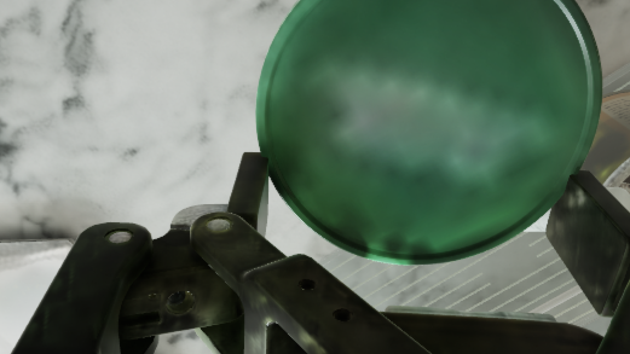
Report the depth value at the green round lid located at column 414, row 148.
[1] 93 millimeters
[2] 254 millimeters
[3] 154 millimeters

[3]

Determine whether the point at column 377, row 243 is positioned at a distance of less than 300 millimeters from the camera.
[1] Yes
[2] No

[1]

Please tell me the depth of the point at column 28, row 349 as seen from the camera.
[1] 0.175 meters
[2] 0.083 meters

[2]

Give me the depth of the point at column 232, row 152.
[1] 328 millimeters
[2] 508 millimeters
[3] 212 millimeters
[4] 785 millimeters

[1]

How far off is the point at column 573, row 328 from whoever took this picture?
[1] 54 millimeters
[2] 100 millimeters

[2]

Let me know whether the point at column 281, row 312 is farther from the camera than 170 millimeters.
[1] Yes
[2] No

[2]

